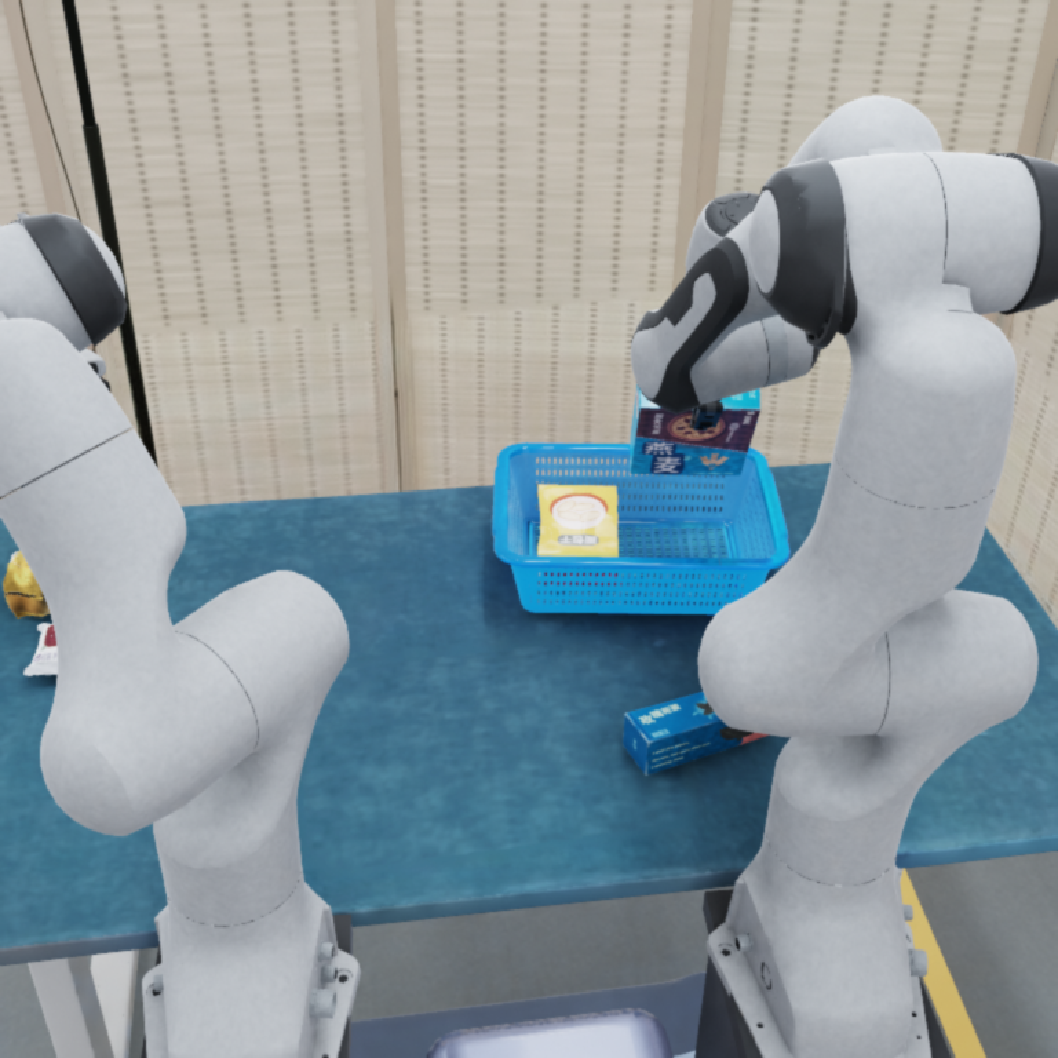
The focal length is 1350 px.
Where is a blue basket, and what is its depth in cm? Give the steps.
Location: (743, 500)
Edge pixels: (492, 527), (787, 530)
Size in pixels = sqrt((787 - 492)^2 + (530 - 527)^2) = 295 px
Physical size: about 35.2 cm
Depth = focal length * physical size / size in pixels = 1350 * 35.2 / 295 = 161.1 cm
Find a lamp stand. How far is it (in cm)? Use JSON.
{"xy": [73, 40], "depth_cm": 176.8}
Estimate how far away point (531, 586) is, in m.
1.60
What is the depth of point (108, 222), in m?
1.91
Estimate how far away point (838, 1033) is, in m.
1.10
